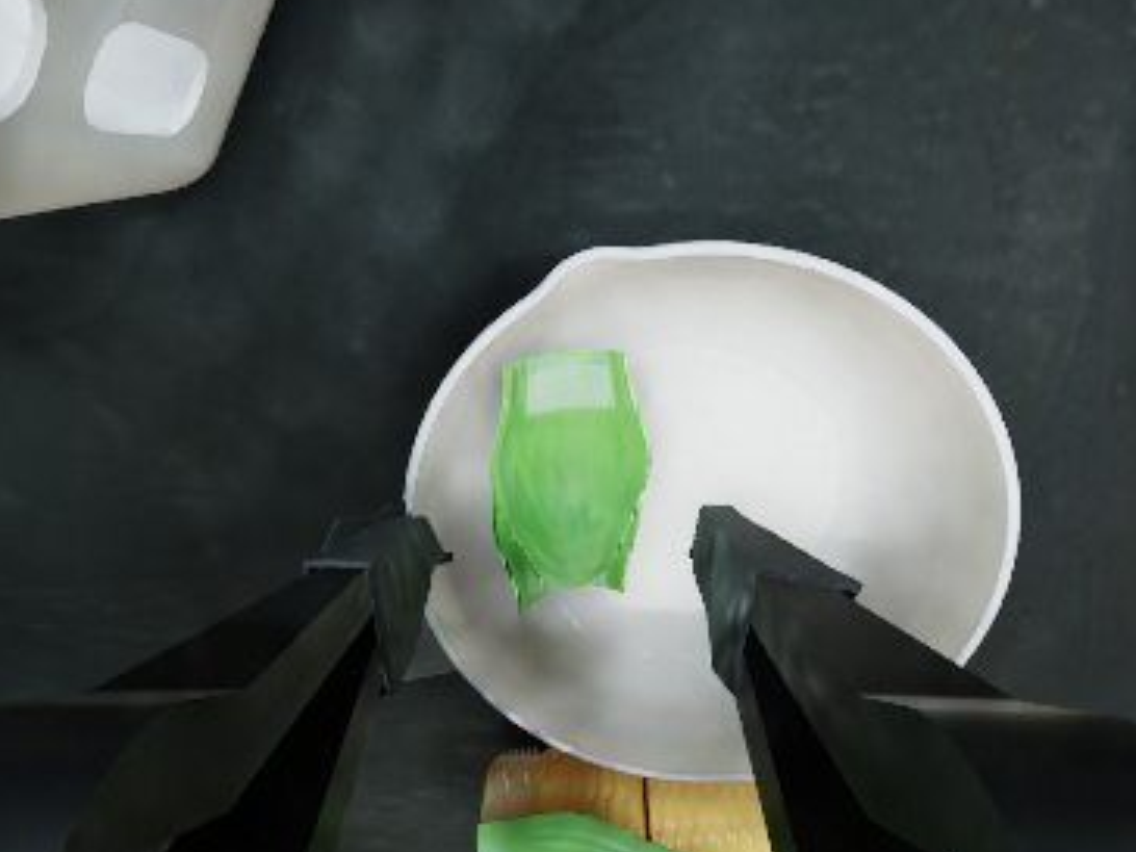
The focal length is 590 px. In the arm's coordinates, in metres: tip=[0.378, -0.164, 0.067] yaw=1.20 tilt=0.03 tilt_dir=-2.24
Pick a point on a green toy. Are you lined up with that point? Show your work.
Green toy: pixel (563, 504)
Where the gripper would land: (571, 481)
Error right in the image ~ -0.002 m
Error up in the image ~ -0.006 m
Image right, in the arm's axes = (cos(yaw), sin(yaw)) = (cos(1.20), sin(1.20)) = (0.362, 0.932)
Image up, in the arm's axes = (-sin(yaw), cos(yaw)) = (-0.932, 0.362)
Move = error right * image right + error up * image up = -0.002 * (0.362, 0.932) + (-0.006) * (-0.932, 0.362) = (0.005, -0.004) m
Goal = tip + move = (0.378, -0.164) + (0.005, -0.004) = (0.383, -0.168) m
Distance to move = sqrt(0.005**2 + (-0.004)**2) = 0.006 m
Lined up (within 0.02 m)? 0.006 < 0.02, so yes
